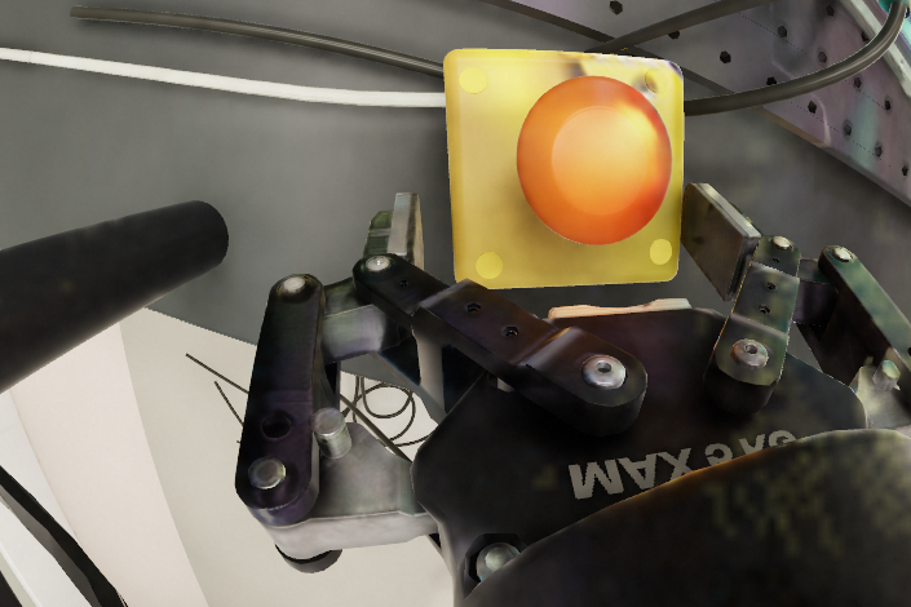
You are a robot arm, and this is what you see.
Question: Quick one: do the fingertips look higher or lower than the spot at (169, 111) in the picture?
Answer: lower

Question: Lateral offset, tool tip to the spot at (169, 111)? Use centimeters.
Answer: 15.2 left

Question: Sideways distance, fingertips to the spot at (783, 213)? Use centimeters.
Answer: 12.1 right

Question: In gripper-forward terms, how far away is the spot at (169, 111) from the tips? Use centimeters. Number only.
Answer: 4.5

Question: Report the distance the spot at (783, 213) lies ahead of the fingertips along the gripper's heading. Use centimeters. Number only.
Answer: 2.3

